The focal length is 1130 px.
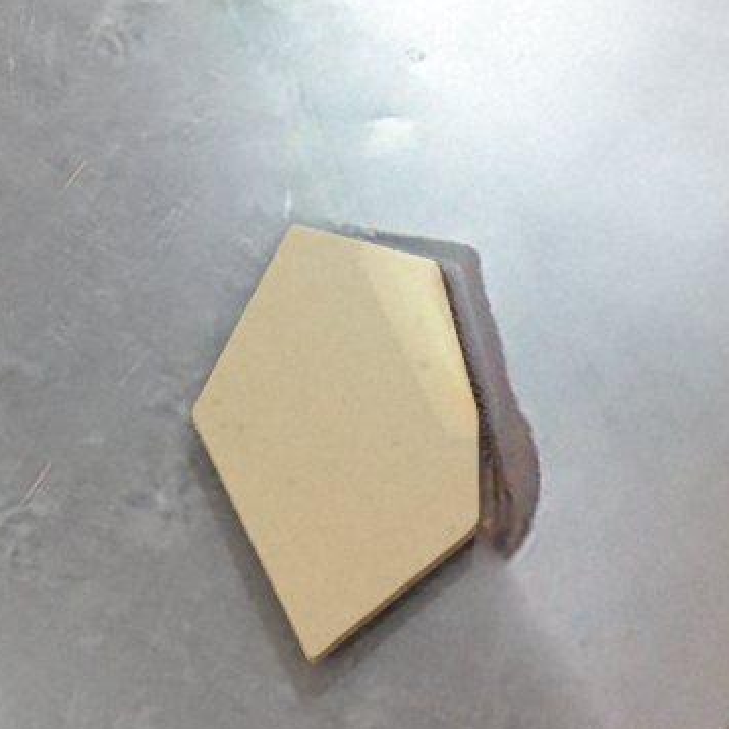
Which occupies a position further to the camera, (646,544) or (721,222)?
(721,222)

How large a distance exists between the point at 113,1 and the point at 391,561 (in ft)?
1.153

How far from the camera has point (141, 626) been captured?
49.6 cm

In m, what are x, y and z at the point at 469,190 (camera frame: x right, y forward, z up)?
(0.055, 0.586, 0.091)

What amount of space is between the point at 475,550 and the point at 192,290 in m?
0.187

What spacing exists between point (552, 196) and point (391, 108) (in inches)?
3.89

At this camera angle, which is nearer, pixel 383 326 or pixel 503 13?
pixel 383 326

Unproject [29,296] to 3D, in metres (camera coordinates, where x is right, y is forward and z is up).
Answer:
(-0.164, 0.554, 0.033)

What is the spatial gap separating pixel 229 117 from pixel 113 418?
0.176m

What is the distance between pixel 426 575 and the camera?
506 mm

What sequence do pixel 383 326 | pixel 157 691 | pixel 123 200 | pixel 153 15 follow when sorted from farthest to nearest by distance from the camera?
pixel 153 15 → pixel 123 200 → pixel 383 326 → pixel 157 691

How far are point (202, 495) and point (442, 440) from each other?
4.42 inches

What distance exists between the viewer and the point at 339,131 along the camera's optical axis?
0.597m

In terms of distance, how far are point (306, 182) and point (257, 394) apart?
0.126 metres

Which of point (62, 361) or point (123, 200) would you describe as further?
point (123, 200)

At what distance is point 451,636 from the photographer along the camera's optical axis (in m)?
0.495

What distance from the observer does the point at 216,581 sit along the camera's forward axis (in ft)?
1.654

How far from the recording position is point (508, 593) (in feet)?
1.646

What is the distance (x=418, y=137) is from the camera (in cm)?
59.7

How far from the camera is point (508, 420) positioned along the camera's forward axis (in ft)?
1.760

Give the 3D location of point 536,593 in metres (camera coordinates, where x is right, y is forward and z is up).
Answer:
(0.076, 0.501, -0.101)

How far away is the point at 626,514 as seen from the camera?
20.28 inches

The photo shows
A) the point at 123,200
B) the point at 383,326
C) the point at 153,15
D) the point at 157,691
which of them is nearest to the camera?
the point at 157,691
